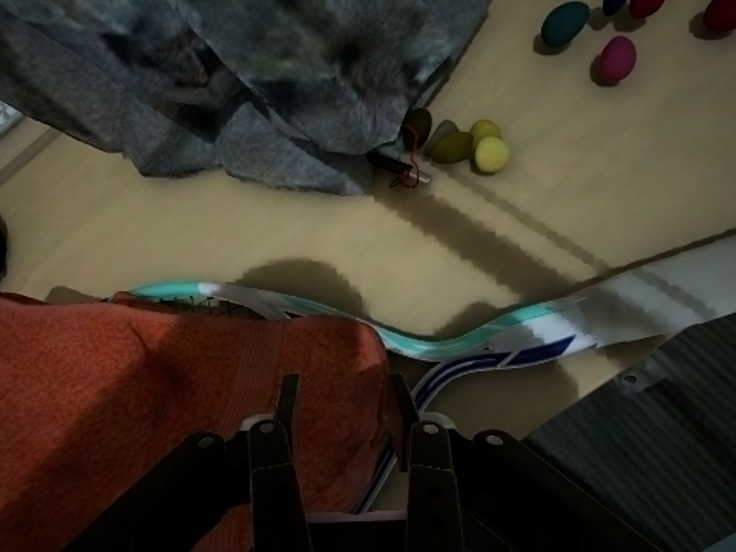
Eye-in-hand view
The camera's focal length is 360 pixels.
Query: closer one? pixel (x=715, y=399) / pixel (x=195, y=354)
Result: pixel (x=195, y=354)
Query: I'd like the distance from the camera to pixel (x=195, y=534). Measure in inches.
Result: 3.9
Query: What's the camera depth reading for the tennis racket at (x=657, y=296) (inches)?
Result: 7.8
